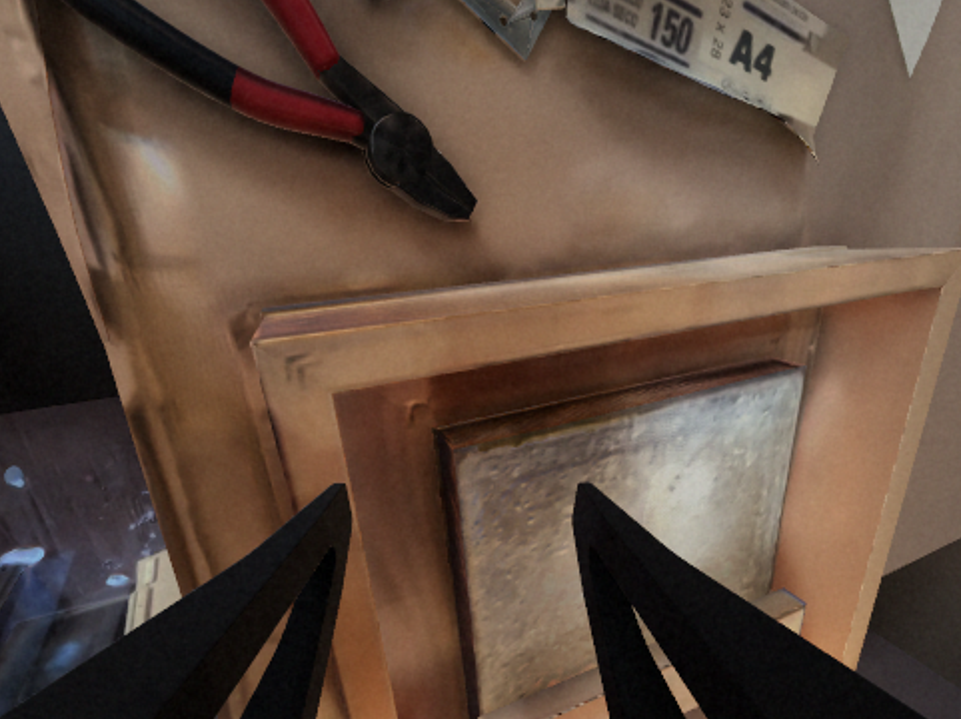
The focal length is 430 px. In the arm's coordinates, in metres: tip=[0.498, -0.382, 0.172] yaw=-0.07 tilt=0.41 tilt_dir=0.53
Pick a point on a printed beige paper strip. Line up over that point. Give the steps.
Printed beige paper strip: pixel (726, 24)
Going straight down, the gripper lands at: (396, 399)
Gap right in the picture: about 0.168 m
Gap up in the picture: about 0.159 m
Picture right, in the arm's axes = (cos(yaw), sin(yaw)) = (cos(-0.07), sin(-0.07)) = (0.998, -0.070)
Picture up, in the arm's axes = (-sin(yaw), cos(yaw)) = (0.070, 0.998)
Move = gap right * picture right + gap up * picture up = 0.168 * (0.998, -0.070) + 0.159 * (0.070, 0.998) = (0.179, 0.147) m
Goal = tip + move = (0.498, -0.382) + (0.179, 0.147) = (0.677, -0.235) m
Length of the move = sqrt(0.179^2 + 0.147^2) = 0.232 m
Already lined up (within 0.02 m)? 0.232 >= 0.02, so no
